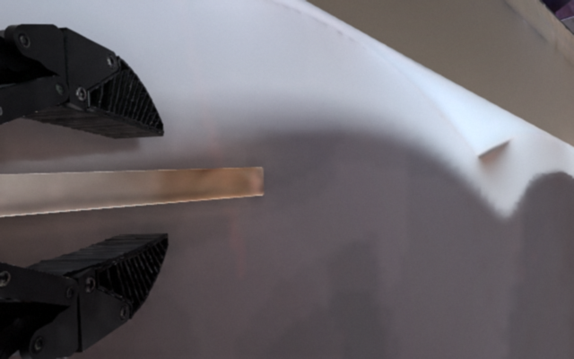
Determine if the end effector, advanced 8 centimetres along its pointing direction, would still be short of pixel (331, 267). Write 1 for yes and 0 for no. 1
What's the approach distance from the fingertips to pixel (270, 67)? 0.078 metres.
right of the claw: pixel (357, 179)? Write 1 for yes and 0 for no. 1
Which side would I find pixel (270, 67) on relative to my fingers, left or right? Right.
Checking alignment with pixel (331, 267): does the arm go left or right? Right.
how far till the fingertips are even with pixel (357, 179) 0.135 metres.
